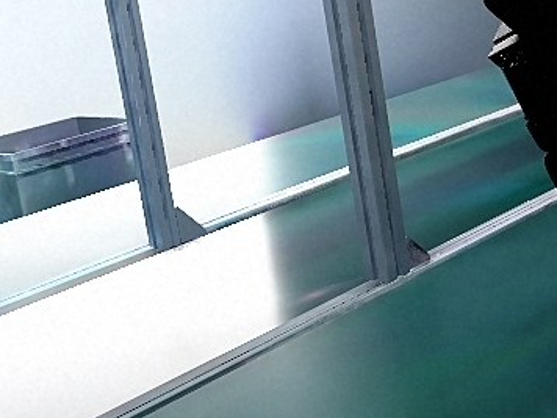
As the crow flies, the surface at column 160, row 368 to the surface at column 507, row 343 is 0.3 m.
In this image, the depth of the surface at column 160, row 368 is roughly 1.1 m.
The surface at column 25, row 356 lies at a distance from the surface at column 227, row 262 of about 0.3 m.
